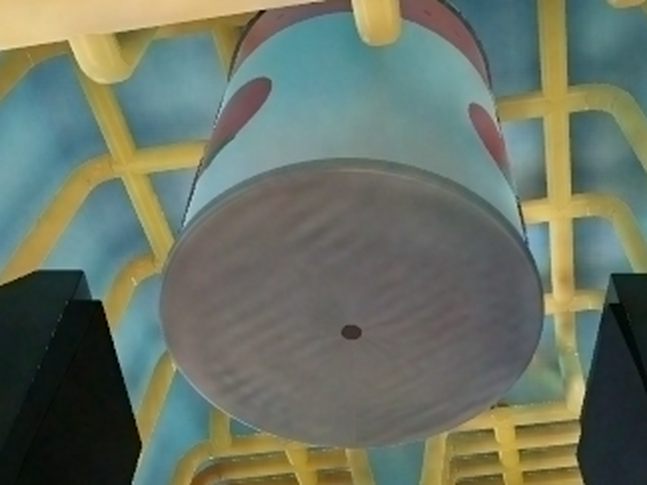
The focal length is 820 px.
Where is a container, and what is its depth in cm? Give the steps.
Location: (318, 284)
Endpoints: (167, 251), (518, 199)
Span in pixels = sqrt((518 - 167)^2 + (251 - 199)^2) = 355 px
Physical span ≈ 4.1 cm
Distance = focal length * physical span / span in pixels = 820 * 4.1 / 355 = 9.5 cm
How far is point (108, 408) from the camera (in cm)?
8.4
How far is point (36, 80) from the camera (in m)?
0.148
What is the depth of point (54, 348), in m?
0.076
